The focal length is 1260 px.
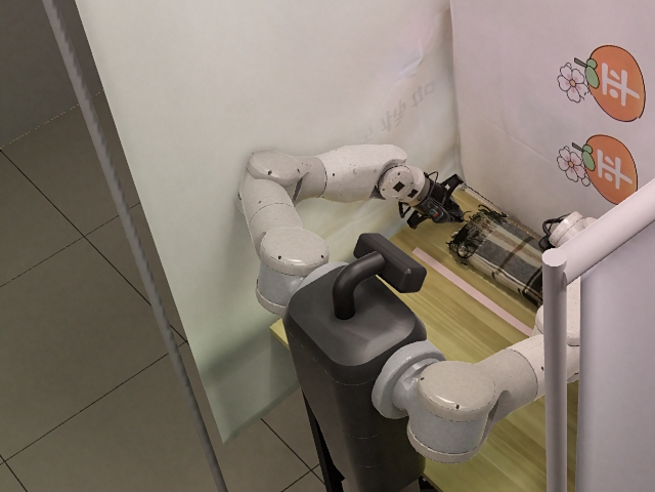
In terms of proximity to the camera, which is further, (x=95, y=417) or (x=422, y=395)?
(x=95, y=417)

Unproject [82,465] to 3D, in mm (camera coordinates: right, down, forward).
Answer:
(-657, 588, 3365)

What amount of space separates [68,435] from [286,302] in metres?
1.568

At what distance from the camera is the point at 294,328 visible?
1943mm

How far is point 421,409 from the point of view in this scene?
6.013ft

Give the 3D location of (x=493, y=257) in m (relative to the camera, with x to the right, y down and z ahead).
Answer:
(0.344, 0.024, 2.601)

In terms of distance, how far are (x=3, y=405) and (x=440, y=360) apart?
1981 millimetres

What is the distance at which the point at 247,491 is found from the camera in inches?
127.43

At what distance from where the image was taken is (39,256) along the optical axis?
394.9cm

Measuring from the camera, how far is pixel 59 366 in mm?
3620

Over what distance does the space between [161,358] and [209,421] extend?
0.938 feet

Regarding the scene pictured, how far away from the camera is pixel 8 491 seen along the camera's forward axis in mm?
3339

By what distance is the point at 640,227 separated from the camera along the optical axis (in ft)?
3.747

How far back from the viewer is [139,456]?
3.360 meters

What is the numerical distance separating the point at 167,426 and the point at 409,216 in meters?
1.106

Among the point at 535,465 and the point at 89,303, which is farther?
the point at 89,303

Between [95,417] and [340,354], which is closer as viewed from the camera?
[340,354]
